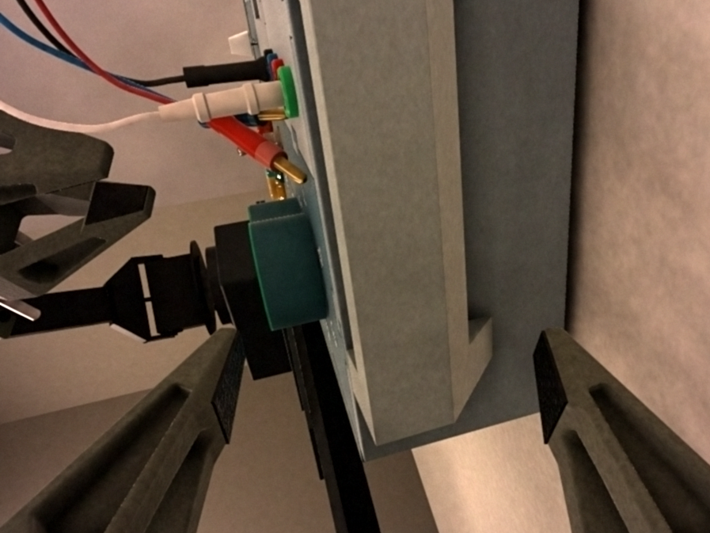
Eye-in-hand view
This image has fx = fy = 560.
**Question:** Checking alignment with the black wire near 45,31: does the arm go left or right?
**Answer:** left

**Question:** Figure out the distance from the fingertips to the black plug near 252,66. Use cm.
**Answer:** about 14 cm

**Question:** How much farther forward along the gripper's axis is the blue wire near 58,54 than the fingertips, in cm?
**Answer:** about 11 cm

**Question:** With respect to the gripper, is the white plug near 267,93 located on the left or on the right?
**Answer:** left

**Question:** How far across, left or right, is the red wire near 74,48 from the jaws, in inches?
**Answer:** left by 4 in

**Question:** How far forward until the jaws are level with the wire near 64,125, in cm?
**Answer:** about 5 cm

